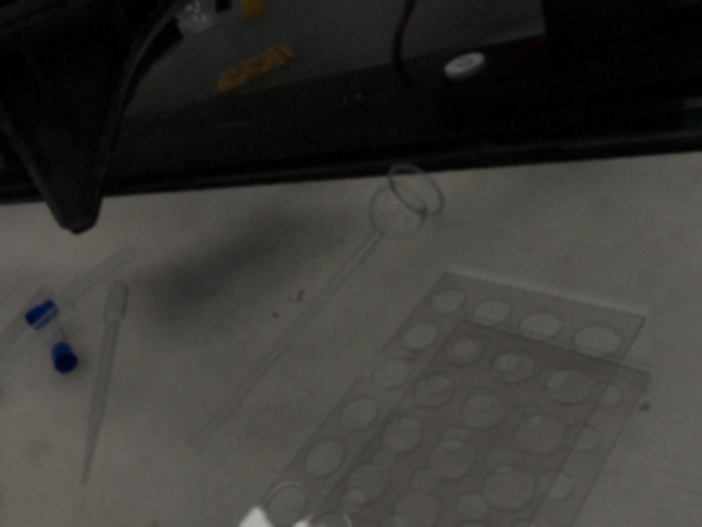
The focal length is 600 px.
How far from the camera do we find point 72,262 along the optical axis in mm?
452

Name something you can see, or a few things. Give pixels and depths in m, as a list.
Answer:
- clear dropper (106, 352): 0.325 m
- clear plastic tube rack (463, 482): 0.169 m
- clear long stem funnel (399, 198): 0.300 m

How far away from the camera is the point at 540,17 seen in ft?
1.560

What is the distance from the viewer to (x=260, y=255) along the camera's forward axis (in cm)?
36.1

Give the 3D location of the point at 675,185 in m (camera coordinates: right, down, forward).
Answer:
(0.145, -0.035, 0.281)

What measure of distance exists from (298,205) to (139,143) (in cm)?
29.5

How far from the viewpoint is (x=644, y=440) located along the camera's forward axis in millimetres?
196

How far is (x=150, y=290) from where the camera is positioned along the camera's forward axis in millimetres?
377

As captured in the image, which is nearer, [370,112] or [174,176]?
[370,112]

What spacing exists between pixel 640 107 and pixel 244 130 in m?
0.314

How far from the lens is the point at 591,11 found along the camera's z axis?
31.9 cm

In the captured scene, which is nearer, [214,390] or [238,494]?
[238,494]

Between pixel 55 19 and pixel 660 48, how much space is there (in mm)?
296

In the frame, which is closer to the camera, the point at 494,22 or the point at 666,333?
the point at 666,333

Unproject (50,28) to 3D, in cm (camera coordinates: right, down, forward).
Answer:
(-12.0, -9.4, 23.2)

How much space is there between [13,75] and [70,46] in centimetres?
2.6

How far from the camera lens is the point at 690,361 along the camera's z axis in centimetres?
21.2

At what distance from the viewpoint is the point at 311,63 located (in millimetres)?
601
